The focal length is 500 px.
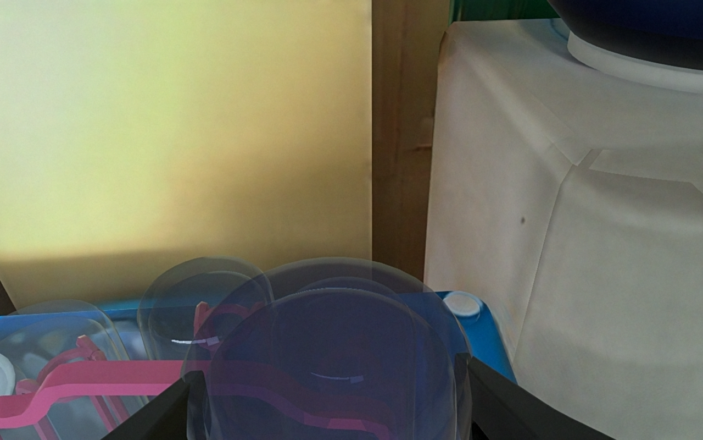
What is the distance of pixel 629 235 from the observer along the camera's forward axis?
254 mm

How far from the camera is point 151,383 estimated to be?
0.16 metres

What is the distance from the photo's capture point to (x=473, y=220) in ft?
1.37

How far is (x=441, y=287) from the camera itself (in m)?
0.56

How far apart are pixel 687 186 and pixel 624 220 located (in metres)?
0.03

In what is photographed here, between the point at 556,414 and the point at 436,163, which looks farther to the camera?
the point at 436,163

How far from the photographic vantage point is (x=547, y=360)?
319 millimetres

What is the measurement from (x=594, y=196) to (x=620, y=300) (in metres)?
0.06

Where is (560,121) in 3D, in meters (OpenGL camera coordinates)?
(0.119, 0.056, -0.286)

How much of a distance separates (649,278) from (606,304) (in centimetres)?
2.8

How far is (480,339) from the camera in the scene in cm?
29.3

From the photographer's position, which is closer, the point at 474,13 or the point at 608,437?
the point at 608,437

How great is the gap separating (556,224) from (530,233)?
3.1 centimetres

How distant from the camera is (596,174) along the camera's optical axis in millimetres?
253

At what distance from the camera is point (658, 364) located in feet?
0.93

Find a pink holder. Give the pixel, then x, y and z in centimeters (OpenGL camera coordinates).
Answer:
(143, 372), at (-6.9, -5.1, -16.8)

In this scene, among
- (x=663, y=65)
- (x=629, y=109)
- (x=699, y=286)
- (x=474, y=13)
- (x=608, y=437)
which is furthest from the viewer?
(x=474, y=13)

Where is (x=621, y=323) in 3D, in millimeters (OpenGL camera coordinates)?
(150, -57, -279)
